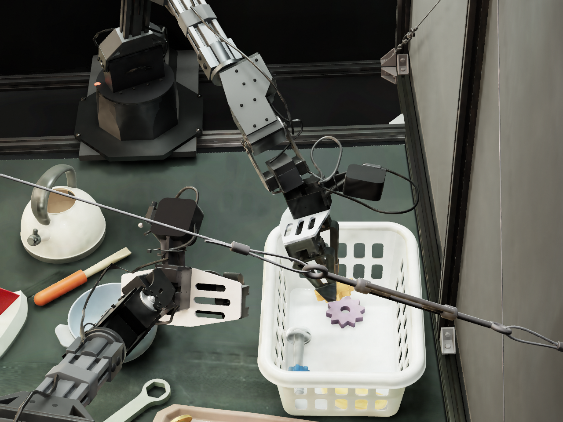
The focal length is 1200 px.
<question>Estimate how far from the lens the pale green toy seen at column 130, row 408 is. No need to be exact. Tell me briefly.</question>
<answer>Its depth is about 1.5 m.</answer>
<question>Depth of point column 110, row 193 from the viewer? No need to be exact. Tell me briefly.</question>
<answer>About 1.9 m from the camera.</answer>
<question>Depth of the purple gear seen at column 357, row 308 from the viewer? No need to be exact. Tell me briefly.</question>
<answer>It's about 1.7 m away.</answer>
<question>How far is point column 414, row 353 from where the picture was taken? No need to be exact. Tell me briefly.</question>
<answer>1.5 m from the camera.</answer>
<question>Point column 336, row 97 is further than the grey bolt seen at column 303, row 335 by how much? No need to be exact. Tell me briefly.</question>
<answer>That's about 0.4 m.</answer>
<question>How far is point column 414, row 353 away from the pale green toy seen at column 130, row 408? No need to be exact. Tell me briefly.</question>
<answer>Straight line: 0.4 m.</answer>
<question>What's the distance to point column 49, row 325 from the camera position? No need to be exact. Tell me briefly.</question>
<answer>I'd estimate 1.7 m.</answer>
<question>In this picture, how far from the camera is point column 216, row 268? No need to be exact. Tell me briefly.</question>
<answer>1.7 m from the camera.</answer>
